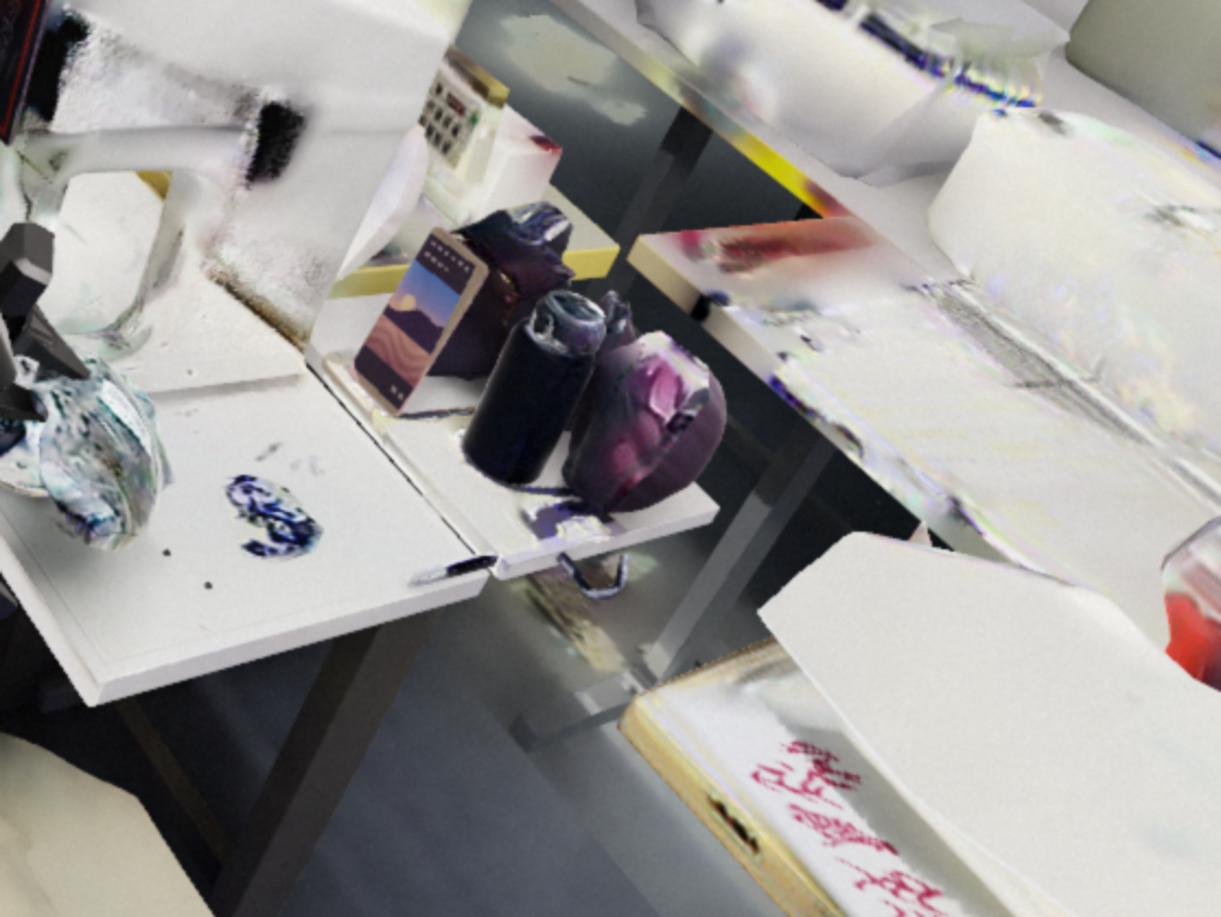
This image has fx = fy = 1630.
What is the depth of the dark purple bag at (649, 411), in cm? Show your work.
Real size ≈ 15.9 cm
Opposite edges: (625, 511), (668, 337)
Size in pixels = √((668 − 625)² + (511 − 337)²) = 179 px
Depth = focal length × real size / size in pixels = 1630 × 15.9 / 179 = 144.8 cm
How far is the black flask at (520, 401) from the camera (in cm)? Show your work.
Real size ≈ 8.0 cm
Opposite edges: (486, 384), (566, 424)
Size in pixels = √((566 − 486)² + (424 − 384)²) = 89 px
Depth = focal length × real size / size in pixels = 1630 × 8.0 / 89 = 146.5 cm
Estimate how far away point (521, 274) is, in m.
1.48
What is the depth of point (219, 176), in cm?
128.3
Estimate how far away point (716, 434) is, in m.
1.42
